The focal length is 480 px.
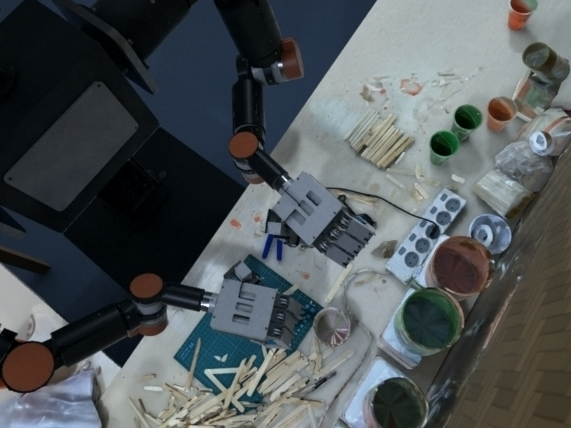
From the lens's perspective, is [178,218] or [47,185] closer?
[47,185]

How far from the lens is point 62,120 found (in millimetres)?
800

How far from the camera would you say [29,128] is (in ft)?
2.492

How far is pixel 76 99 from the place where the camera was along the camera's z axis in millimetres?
801

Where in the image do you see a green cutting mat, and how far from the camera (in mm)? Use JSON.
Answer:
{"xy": [216, 344], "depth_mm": 1147}

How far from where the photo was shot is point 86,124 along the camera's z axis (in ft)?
2.785

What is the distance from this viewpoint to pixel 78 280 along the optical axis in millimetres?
2028

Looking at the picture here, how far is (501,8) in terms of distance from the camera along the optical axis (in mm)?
1337

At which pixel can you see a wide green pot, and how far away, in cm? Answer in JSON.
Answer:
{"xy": [417, 326], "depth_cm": 92.4}

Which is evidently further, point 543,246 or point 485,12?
point 485,12

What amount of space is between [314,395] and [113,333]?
0.457 metres

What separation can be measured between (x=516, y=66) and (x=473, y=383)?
0.900 metres

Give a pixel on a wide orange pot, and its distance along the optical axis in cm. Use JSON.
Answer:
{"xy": [456, 268], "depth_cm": 95.5}

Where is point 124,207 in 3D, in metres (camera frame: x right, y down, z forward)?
(-0.536, -0.022, 1.602)

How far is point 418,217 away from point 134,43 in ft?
2.375

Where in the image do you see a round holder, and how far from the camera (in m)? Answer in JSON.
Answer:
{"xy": [329, 319], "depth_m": 1.132}

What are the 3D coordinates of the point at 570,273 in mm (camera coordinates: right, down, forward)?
(350, 73, 598)

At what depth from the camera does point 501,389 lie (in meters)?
0.608

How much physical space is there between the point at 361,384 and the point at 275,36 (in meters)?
0.744

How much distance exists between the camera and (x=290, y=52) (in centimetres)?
111.4

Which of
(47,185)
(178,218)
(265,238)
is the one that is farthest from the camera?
(178,218)
